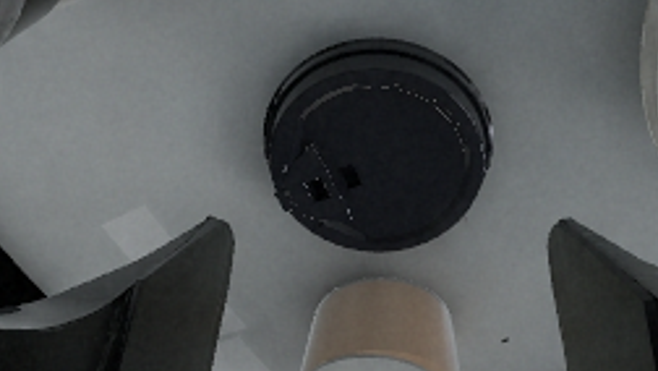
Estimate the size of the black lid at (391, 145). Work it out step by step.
True span ≈ 8.7 cm
Edge pixels: (264, 145), (493, 145)
Apparent span = 493 − 264 = 229 px
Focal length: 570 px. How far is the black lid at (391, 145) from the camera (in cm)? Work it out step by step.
Distance from the camera = focal length × true span ÷ apparent span = 570 × 8.7 ÷ 229 = 21.7 cm
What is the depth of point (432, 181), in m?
0.213
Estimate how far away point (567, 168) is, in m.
0.223
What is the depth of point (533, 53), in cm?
20.0
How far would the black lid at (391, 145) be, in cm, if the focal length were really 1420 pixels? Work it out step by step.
Distance from the camera = focal length × true span ÷ apparent span = 1420 × 8.7 ÷ 229 = 53.9 cm
